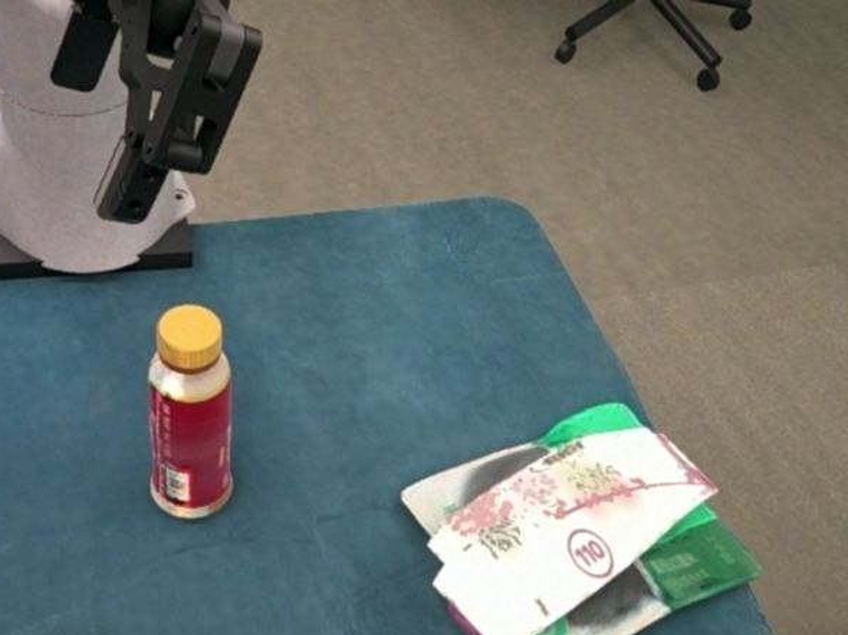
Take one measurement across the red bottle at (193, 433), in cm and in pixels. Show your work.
Actual size: about 5.2 cm
Opposite edges: (150, 435), (231, 433)
Size in pixels = sqrt((231 - 150)^2 + (435 - 433)^2) = 81 px
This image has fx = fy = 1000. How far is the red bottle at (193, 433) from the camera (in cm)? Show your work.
Depth = focal length * actual size / size in pixels = 1000 * 5.2 / 81 = 64.2 cm
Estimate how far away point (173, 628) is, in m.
0.647
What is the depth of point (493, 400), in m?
0.803
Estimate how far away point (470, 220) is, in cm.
94.1
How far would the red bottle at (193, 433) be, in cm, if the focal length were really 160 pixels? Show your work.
Depth = focal length * actual size / size in pixels = 160 * 5.2 / 81 = 10.3 cm
